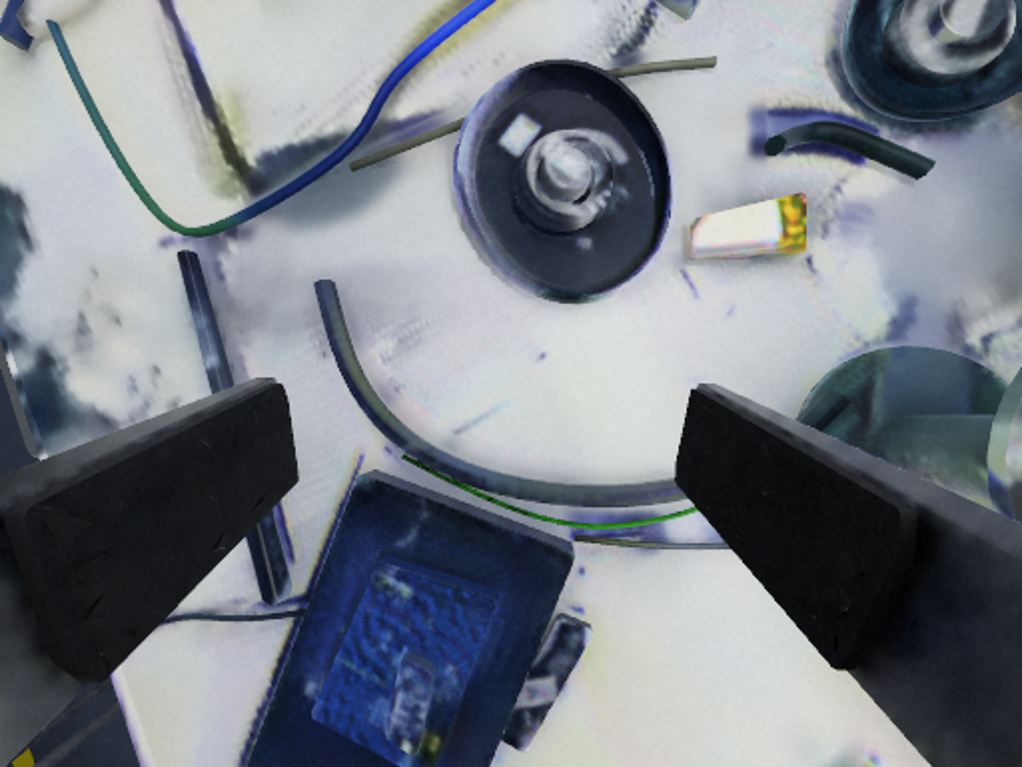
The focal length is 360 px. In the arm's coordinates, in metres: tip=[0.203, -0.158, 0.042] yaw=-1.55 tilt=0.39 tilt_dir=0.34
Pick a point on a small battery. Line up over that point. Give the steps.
Small battery: pixel (771, 226)
Where the gripper would land: (513, 423)
Offset right in the image ≈ 0.096 m
Offset up in the image ≈ 0.073 m
Image right, in the arm's axes = (cos(yaw), sin(yaw)) = (cos(-1.55), sin(-1.55)) = (0.021, -1.000)
Image up, in the arm's axes = (-sin(yaw), cos(yaw)) = (1.000, 0.021)
Move = offset right · image right + offset up · image up = 0.096 · (0.021, -1.000) + 0.073 · (1.000, 0.021) = (0.075, -0.094) m
New position = tip + move = (0.203, -0.158) + (0.075, -0.094) = (0.278, -0.252) m
Distance to move = √(0.075² + (-0.094)²) = 0.120 m
Lined up to begin with (within 0.02 m)? 0.120 ≥ 0.02, so no
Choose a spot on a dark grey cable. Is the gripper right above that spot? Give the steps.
Dark grey cable: pixel (382, 412)
Where the gripper would land: (513, 423)
Offset right in the image ≈ -0.050 m
Offset up in the image ≈ 0.004 m
Image right, in the arm's axes = (cos(yaw), sin(yaw)) = (cos(-1.55), sin(-1.55)) = (0.021, -1.000)
Image up, in the arm's axes = (-sin(yaw), cos(yaw)) = (1.000, 0.021)
Move = offset right · image right + offset up · image up = -0.050 · (0.021, -1.000) + 0.004 · (1.000, 0.021) = (0.003, 0.050) m
New position = tip + move = (0.203, -0.158) + (0.003, 0.050) = (0.206, -0.108) m
Distance to move = √(0.003² + 0.050²) = 0.050 m
Lined up (within 0.02 m)? 0.050 ≥ 0.02, so no
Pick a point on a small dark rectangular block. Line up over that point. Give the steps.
Small dark rectangular block: pixel (541, 694)
Where the gripper would land: (513, 423)
Offset right in the image ≈ 0.012 m
Offset up in the image ≈ -0.098 m
Image right, in the arm's axes = (cos(yaw), sin(yaw)) = (cos(-1.55), sin(-1.55)) = (0.021, -1.000)
Image up, in the arm's axes = (-sin(yaw), cos(yaw)) = (1.000, 0.021)
Move = offset right · image right + offset up · image up = 0.012 · (0.021, -1.000) + (-0.098) · (1.000, 0.021) = (-0.098, -0.014) m
New position = tip + move = (0.203, -0.158) + (-0.098, -0.014) = (0.105, -0.172) m
Distance to move = √((-0.098)² + (-0.014)²) = 0.099 m
Lined up to begin with (within 0.02 m)? 0.099 ≥ 0.02, so no
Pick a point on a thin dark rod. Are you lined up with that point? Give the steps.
Thin dark rod: pixel (212, 342)
Where the gripper would land: (513, 423)
Offset right in the image ≈ -0.123 m
Offset up in the image ≈ 0.032 m
Image right, in the arm's axes = (cos(yaw), sin(yaw)) = (cos(-1.55), sin(-1.55)) = (0.021, -1.000)
Image up, in the arm's axes = (-sin(yaw), cos(yaw)) = (1.000, 0.021)
Move = offset right · image right + offset up · image up = -0.123 · (0.021, -1.000) + 0.032 · (1.000, 0.021) = (0.029, 0.124) m
New position = tip + move = (0.203, -0.158) + (0.029, 0.124) = (0.232, -0.034) m
Distance to move = √(0.029² + 0.124²) = 0.127 m
Lined up (within 0.02 m)? 0.127 ≥ 0.02, so no
